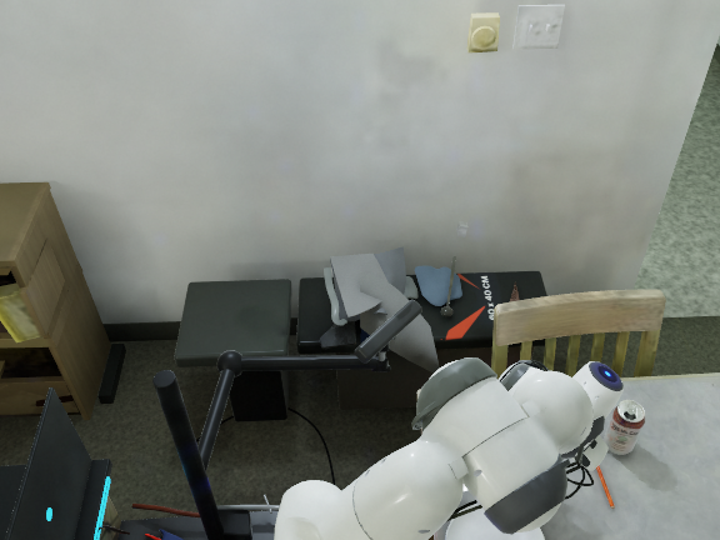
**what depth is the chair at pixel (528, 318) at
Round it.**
Roughly 6 ft.

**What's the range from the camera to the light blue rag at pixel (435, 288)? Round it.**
Roughly 8 ft.

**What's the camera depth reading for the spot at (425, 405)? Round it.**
Roughly 3 ft.

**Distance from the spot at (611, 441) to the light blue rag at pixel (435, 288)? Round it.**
Roughly 3 ft.

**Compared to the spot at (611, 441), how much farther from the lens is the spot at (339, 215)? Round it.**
Roughly 3 ft.

